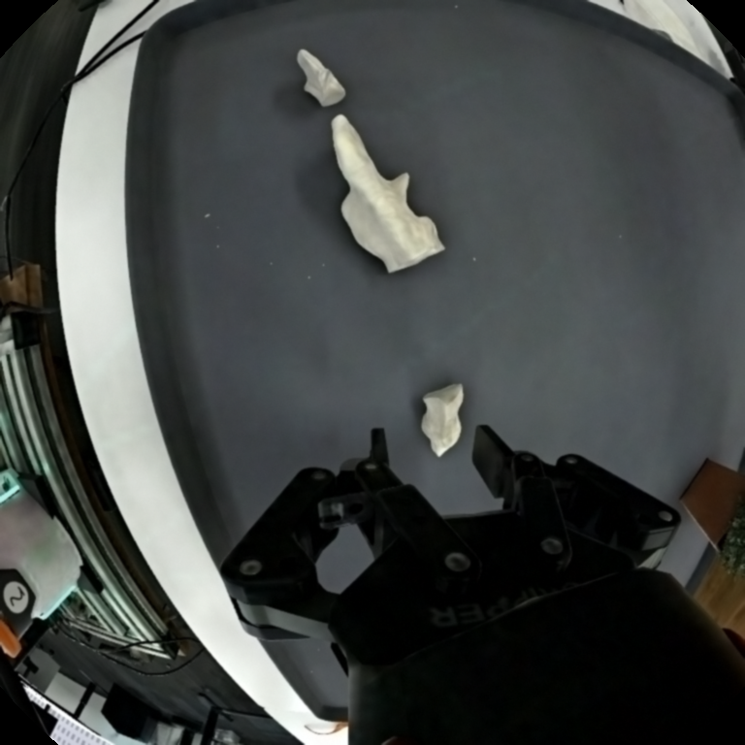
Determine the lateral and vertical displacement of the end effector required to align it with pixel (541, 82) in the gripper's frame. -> Adjust 3.5in to the right and 9.2in up.
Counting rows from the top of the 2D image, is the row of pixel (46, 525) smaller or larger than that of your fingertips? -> The row number is larger for pixel (46, 525).
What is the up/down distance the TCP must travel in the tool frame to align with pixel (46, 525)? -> 5.5in down.
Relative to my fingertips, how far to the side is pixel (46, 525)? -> That's 15.2in to the left.
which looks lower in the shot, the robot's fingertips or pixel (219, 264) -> The robot's fingertips are lower in the shot.
